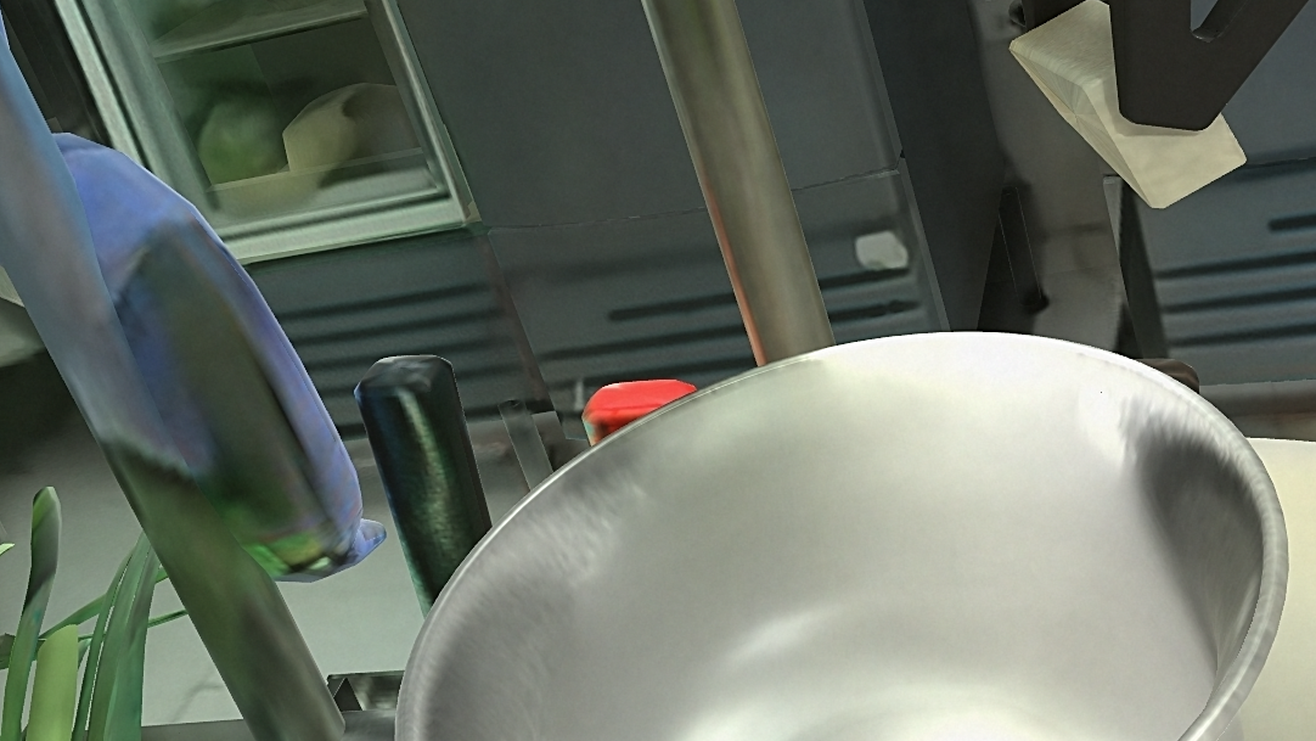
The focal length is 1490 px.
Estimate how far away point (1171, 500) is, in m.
0.306
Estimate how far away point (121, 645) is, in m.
0.601
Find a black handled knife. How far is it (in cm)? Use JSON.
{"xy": [436, 499], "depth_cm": 53.7}
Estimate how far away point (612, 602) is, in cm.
35.2
